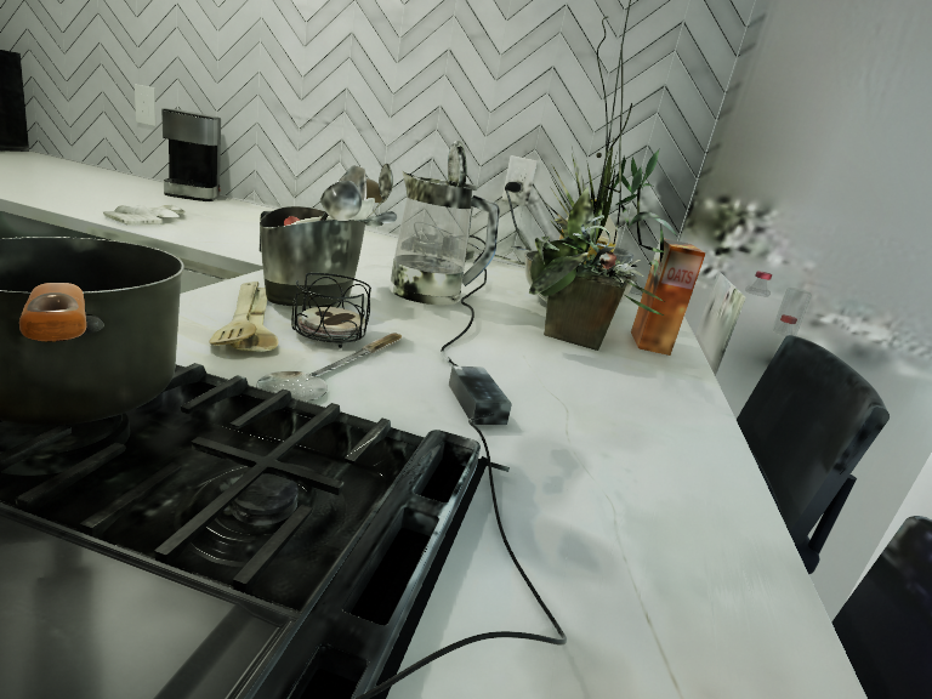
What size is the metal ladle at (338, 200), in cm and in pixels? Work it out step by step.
True size ≈ 6.4 cm
Edges: (320, 200), (361, 200)
Size in the image = 361 − 320 = 41 px
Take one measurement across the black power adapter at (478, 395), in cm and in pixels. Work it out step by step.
True size ≈ 6.0 cm
Edges: (462, 408), (496, 382)
Size in the image = √((496 − 462)² + (408 − 382)²) = 43 px
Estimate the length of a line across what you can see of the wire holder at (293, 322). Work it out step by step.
True size ≈ 11.8 cm
Edges: (293, 302), (369, 313)
Size in the image = √((369 − 293)² + (313 − 302)²) = 77 px
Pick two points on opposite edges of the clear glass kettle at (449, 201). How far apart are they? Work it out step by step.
True size ≈ 30.7 cm
Edges: (440, 295), (456, 141)
Size in the image = √((456 − 440)² + (295 − 141)²) = 155 px
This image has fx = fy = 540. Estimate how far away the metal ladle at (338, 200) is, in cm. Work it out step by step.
Depth = focal length × true size ÷ size in the image = 540 × 6.4 ÷ 41 = 84.3 cm
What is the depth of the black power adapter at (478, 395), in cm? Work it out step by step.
Depth = focal length × true size ÷ size in the image = 540 × 6.0 ÷ 43 = 75.3 cm
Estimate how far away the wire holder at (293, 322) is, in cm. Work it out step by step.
Depth = focal length × true size ÷ size in the image = 540 × 11.8 ÷ 77 = 82.8 cm
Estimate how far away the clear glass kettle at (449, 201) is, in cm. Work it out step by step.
Depth = focal length × true size ÷ size in the image = 540 × 30.7 ÷ 155 = 107.0 cm
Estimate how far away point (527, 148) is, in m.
1.55
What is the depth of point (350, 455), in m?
0.51
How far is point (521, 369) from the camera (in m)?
0.88
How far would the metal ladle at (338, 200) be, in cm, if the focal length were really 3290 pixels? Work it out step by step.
Depth = focal length × true size ÷ size in the image = 3290 × 6.4 ÷ 41 = 513.6 cm
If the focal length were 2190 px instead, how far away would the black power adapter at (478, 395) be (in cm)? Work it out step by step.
Depth = focal length × true size ÷ size in the image = 2190 × 6.0 ÷ 43 = 305.6 cm
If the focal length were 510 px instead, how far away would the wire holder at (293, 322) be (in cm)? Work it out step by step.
Depth = focal length × true size ÷ size in the image = 510 × 11.8 ÷ 77 = 78.2 cm
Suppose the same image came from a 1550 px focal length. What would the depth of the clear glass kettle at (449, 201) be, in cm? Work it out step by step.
Depth = focal length × true size ÷ size in the image = 1550 × 30.7 ÷ 155 = 307.0 cm
